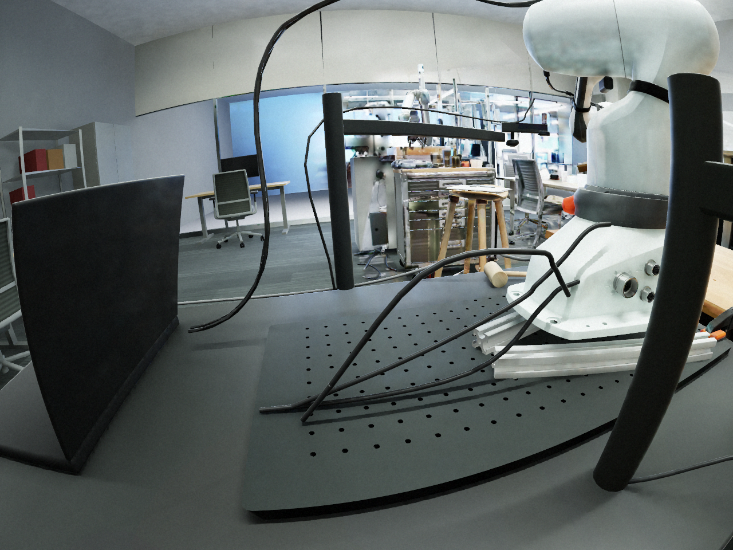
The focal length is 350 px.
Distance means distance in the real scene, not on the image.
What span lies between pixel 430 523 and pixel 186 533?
17.7 cm

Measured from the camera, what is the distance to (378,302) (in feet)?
1.889

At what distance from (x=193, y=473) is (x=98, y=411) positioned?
13.5 centimetres

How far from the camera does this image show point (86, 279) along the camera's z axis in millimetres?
245

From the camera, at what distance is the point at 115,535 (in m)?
0.163

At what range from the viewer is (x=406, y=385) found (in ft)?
1.087

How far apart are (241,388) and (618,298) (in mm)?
422

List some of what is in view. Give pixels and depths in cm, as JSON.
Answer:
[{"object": "stool", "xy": [481, 222], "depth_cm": 152.3}, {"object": "wooden mallet", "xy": [490, 271], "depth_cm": 60.8}, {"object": "black panel", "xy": [108, 285], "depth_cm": 28.7}]

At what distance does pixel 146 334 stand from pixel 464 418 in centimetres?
39.8

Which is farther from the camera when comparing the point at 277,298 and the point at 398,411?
the point at 277,298

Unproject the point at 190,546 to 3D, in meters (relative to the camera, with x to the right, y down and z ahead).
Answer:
(-0.124, 0.191, 0.171)

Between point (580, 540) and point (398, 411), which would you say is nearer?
point (580, 540)

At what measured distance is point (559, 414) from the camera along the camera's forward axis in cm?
26.1

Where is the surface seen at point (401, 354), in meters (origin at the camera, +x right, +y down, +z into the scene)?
(0.039, 0.090, 0.387)

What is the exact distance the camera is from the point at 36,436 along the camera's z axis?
0.727 ft

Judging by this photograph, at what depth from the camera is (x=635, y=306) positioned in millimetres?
301

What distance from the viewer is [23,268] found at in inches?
6.18
